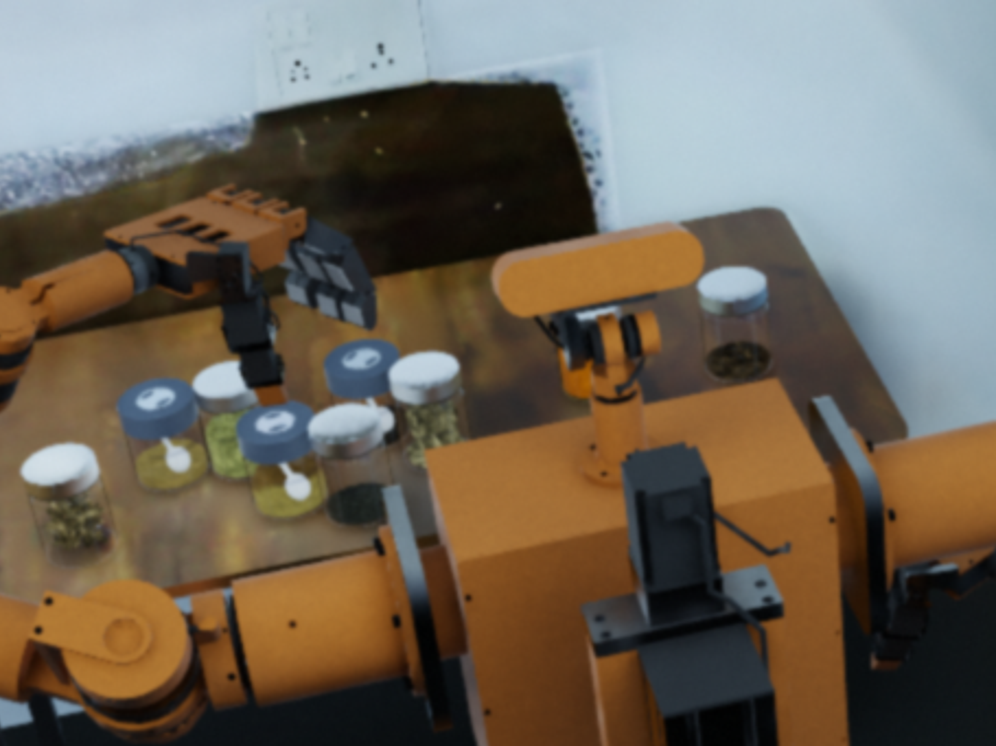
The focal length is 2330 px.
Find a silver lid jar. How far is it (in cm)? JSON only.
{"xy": [71, 537], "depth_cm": 255.8}
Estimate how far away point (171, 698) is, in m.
1.772
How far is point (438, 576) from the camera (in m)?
1.816
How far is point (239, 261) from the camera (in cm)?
209.2
